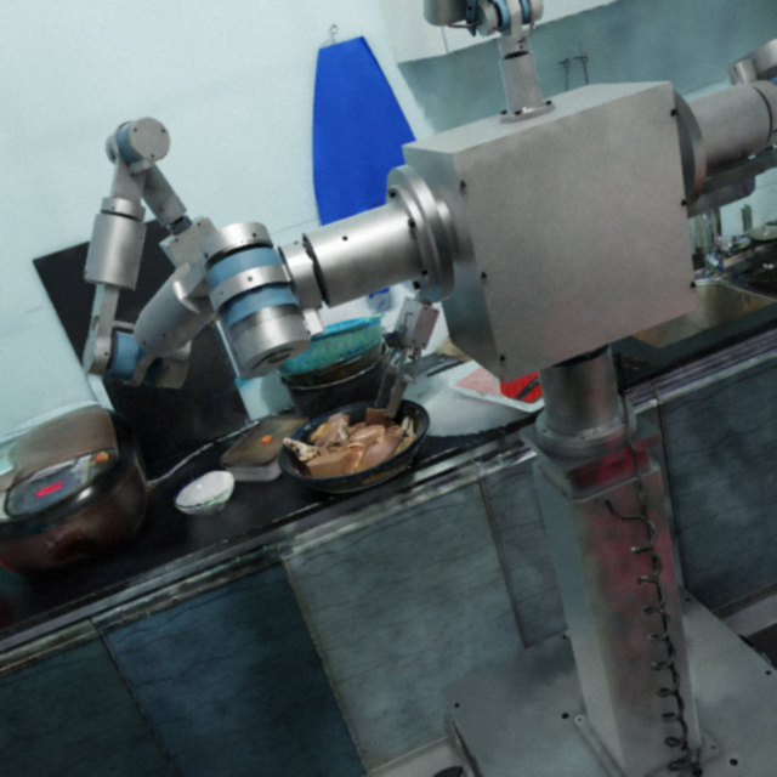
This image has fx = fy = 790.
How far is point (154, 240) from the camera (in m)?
1.63
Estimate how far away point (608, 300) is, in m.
0.94
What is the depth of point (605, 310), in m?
0.95
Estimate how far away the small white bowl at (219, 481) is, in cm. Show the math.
True size ~ 11.7 cm
Opposite edges: (174, 504), (231, 475)
Size in pixels = sqrt((231 - 174)**2 + (504 - 475)**2) = 64 px
Distance from the camera = focal length * true size / size in pixels = 790 * 11.7 / 64 = 144.4 cm
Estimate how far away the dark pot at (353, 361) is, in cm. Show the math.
True size ~ 20.6 cm
Opposite edges: (290, 381), (382, 345)
Size in pixels = sqrt((382 - 290)**2 + (381 - 345)**2) = 99 px
Distance from the camera = focal length * true size / size in pixels = 790 * 20.6 / 99 = 164.4 cm
